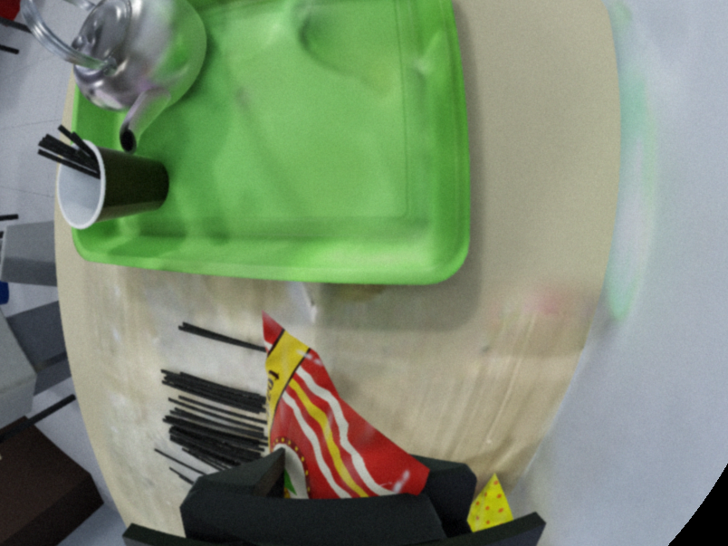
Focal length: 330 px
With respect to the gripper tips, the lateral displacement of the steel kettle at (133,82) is 14.5 centimetres to the left.
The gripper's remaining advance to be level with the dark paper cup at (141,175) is 8.6 centimetres.
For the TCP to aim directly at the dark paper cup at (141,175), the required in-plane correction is 15.1 centimetres to the left and 17.1 centimetres up.
